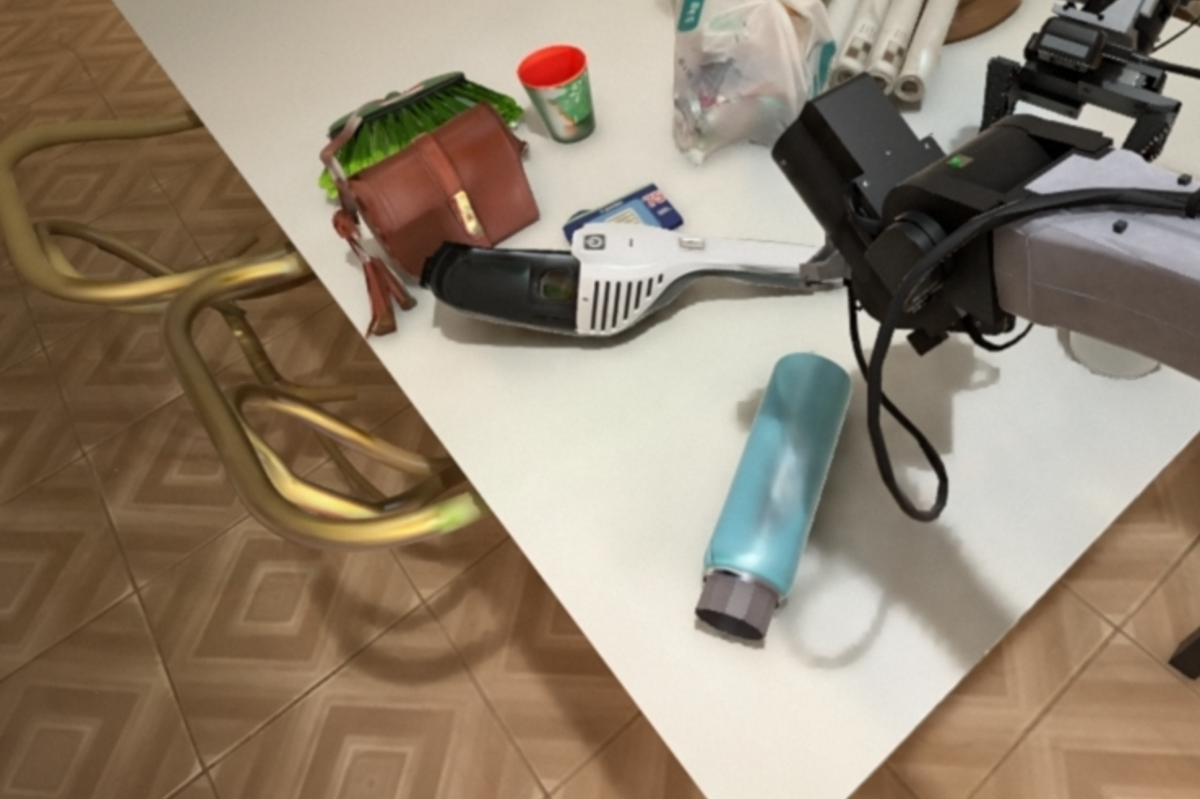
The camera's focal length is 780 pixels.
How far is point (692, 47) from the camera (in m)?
0.88
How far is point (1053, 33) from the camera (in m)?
0.53
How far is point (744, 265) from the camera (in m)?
0.77
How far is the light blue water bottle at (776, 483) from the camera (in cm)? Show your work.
Actual span ≈ 24.1 cm
Edges: (727, 633), (819, 356)
Span in pixels = √((819 − 727)² + (633 − 356)²) = 292 px
Depth = focal length × actual span ÷ span in pixels = 780 × 24.1 ÷ 292 = 64.4 cm
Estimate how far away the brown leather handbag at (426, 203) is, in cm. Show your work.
Actual span ≈ 21.5 cm
Edges: (336, 230), (525, 174)
Span in pixels = √((525 − 336)² + (230 − 174)²) = 197 px
Depth = focal length × actual span ÷ span in pixels = 780 × 21.5 ÷ 197 = 85.1 cm
